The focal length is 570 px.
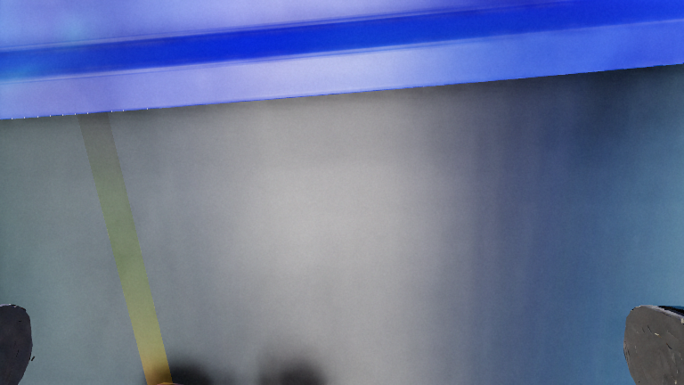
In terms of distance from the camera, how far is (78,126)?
0.450 feet

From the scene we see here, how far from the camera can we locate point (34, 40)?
0.128 m

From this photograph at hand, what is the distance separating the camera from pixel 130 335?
15.9 centimetres

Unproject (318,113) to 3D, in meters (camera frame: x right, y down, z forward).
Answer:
(-0.005, -0.018, 0.133)

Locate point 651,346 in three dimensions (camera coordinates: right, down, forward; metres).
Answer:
(0.045, 0.022, 0.083)

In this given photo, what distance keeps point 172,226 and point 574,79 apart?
0.102 m

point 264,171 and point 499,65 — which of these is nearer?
point 499,65

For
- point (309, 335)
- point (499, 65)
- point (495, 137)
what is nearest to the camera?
point (499, 65)

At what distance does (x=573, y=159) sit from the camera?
0.134m

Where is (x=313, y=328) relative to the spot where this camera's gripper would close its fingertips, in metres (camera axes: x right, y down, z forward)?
(-0.006, 0.019, 0.047)

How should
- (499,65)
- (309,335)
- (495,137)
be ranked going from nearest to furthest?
(499,65), (495,137), (309,335)

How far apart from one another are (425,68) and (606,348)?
3.69 inches

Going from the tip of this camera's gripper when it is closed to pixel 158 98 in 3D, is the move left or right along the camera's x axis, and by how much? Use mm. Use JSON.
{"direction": "left", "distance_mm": 36}

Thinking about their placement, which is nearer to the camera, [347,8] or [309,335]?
[347,8]

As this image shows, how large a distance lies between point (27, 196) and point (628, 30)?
14.3 cm

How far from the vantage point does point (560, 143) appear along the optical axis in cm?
13.2

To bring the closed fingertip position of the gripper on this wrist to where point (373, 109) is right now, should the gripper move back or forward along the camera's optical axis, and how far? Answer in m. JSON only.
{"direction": "forward", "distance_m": 0.024}

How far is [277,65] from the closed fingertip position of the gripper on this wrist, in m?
0.045

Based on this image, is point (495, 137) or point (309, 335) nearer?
point (495, 137)

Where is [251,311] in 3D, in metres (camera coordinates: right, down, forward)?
(-0.024, 0.032, 0.154)

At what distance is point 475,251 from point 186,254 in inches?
2.92

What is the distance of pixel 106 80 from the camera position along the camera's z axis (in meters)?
0.117

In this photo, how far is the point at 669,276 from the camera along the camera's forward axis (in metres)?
0.143

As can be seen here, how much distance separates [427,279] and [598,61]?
6.6 centimetres

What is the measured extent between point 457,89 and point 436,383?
82 millimetres

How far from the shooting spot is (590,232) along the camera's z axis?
0.140 metres

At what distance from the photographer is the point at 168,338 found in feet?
0.519
